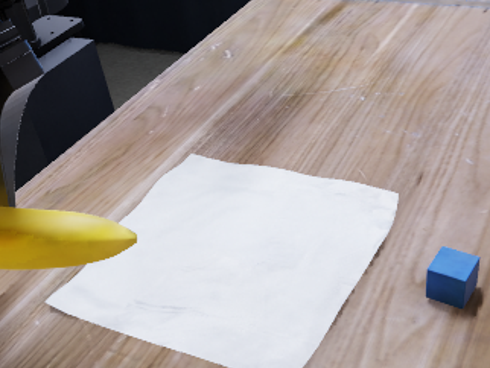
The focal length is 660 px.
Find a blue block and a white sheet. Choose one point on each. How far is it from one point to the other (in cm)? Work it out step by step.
Blue block: at (461, 271), depth ≈ 41.7 cm
White sheet: at (279, 259), depth ≈ 48.3 cm
Difference across the image ≈ 11.3 cm
Depth difference = 48.3 − 41.7 = 6.6 cm
Total distance = √(difference across the image² + depth difference²) = √(11.3² + 6.6²) = 13.1 cm
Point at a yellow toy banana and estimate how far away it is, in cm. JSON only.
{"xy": [2, 250], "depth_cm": 35.8}
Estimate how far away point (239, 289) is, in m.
0.465
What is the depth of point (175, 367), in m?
0.420
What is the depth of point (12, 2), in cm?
78.6
